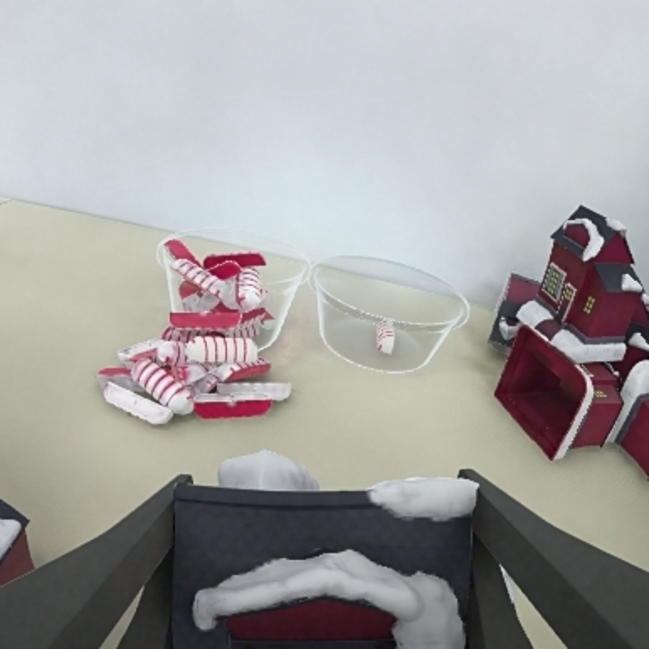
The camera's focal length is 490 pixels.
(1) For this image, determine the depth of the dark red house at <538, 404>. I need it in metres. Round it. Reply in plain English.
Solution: I'd say 0.39 m.
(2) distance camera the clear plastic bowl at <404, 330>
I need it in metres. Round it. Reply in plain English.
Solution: Roughly 0.36 m.
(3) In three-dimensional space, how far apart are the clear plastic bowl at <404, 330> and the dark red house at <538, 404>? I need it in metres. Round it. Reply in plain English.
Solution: 0.15 m
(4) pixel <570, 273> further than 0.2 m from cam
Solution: Yes.
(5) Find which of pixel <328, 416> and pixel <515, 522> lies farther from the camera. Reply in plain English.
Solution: My answer is pixel <328, 416>.
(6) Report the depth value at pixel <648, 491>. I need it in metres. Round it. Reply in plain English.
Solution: It's 0.31 m away.
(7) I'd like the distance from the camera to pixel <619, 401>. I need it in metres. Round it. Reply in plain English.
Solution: Looks like 0.34 m.
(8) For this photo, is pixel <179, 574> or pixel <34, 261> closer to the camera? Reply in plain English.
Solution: The closer one is pixel <179, 574>.
